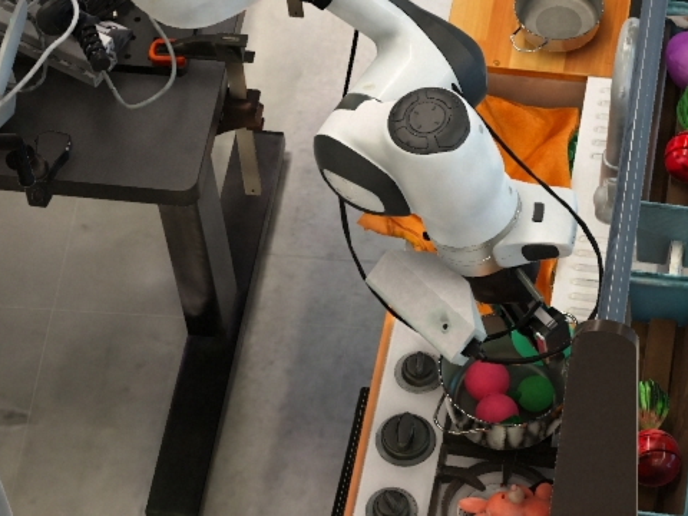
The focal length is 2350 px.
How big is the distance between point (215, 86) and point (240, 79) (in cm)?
3.3

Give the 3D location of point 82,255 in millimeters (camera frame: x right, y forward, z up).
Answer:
(-356, 3203, 3)

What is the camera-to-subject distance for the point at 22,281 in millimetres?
3184

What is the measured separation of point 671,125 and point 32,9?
0.671 m

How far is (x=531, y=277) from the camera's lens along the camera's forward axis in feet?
6.989

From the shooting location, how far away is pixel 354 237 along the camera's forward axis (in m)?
3.191

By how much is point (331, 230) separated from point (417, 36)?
3.716 ft

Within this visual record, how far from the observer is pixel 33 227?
3.236 m

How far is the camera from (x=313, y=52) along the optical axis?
3.386m

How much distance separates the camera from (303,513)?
294.9cm

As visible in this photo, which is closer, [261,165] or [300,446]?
[300,446]

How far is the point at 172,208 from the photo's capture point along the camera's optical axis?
9.294ft

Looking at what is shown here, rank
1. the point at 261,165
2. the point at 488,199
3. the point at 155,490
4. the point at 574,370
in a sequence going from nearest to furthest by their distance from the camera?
the point at 574,370 < the point at 488,199 < the point at 155,490 < the point at 261,165

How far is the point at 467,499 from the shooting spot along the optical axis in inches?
88.48

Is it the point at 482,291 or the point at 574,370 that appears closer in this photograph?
the point at 574,370

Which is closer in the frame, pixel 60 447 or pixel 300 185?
pixel 60 447

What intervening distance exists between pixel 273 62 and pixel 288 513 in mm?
740

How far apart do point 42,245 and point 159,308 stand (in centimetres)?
20.1

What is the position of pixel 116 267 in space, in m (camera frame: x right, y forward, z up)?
(-0.308, 3.188, -0.013)

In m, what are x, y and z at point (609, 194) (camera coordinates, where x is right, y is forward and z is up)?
(0.270, 2.389, 0.065)

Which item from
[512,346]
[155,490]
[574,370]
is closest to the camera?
[574,370]

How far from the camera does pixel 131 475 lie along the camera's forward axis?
2.998 meters

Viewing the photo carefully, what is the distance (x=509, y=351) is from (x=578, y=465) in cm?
40.3
